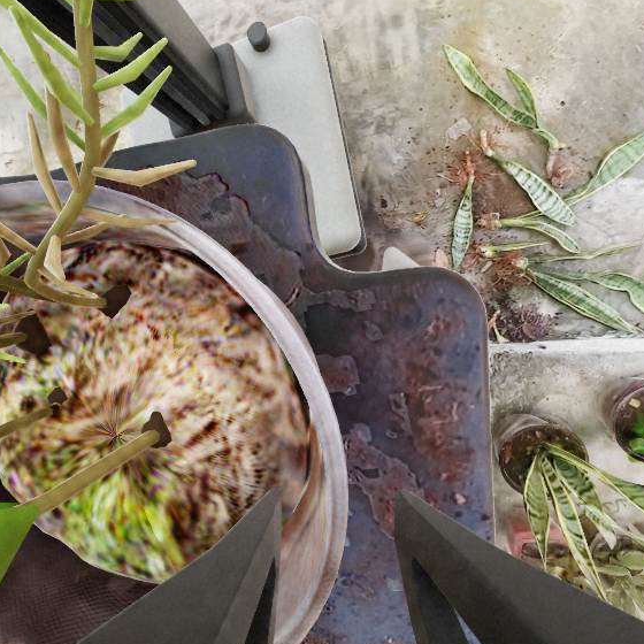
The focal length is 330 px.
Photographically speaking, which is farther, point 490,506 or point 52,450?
point 490,506

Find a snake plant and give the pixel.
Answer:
(535,464)

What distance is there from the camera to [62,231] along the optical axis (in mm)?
68

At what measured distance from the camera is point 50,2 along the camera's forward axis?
0.338 metres

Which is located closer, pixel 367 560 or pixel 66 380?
pixel 66 380

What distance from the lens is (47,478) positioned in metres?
0.126

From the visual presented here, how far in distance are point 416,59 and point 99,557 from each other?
1.024m

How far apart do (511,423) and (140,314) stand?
2.787ft

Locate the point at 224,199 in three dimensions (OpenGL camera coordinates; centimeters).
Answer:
(-5.7, 7.1, -19.2)

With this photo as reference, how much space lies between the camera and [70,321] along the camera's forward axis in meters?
0.119

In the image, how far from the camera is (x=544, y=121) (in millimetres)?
783

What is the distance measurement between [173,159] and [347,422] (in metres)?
0.188

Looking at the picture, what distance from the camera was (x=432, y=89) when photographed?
799 millimetres

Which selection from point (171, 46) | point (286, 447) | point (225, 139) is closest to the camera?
point (286, 447)

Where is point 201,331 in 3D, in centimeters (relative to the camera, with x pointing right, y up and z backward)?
(-4.1, -0.3, -11.3)

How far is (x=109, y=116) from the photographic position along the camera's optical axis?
92.9cm

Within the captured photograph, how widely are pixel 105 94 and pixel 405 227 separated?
0.920m

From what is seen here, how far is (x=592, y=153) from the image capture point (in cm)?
78.4
